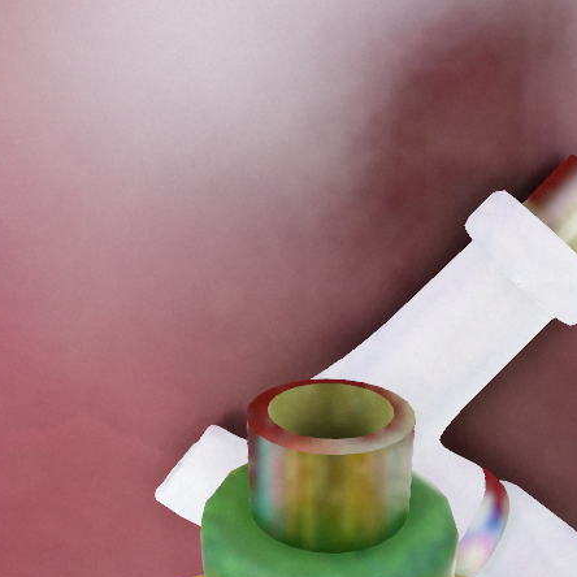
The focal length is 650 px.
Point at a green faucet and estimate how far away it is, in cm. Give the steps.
Location: (322, 510)
Endpoints: (201, 552), (457, 552)
Size in pixels = 457 − 201 = 256 px
Actual size ≈ 2.6 cm
Depth = focal length × actual size ÷ size in pixels = 650 × 2.6 ÷ 256 = 6.6 cm
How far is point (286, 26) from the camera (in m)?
0.120
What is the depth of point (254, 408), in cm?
7.0
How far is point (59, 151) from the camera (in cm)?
13.5
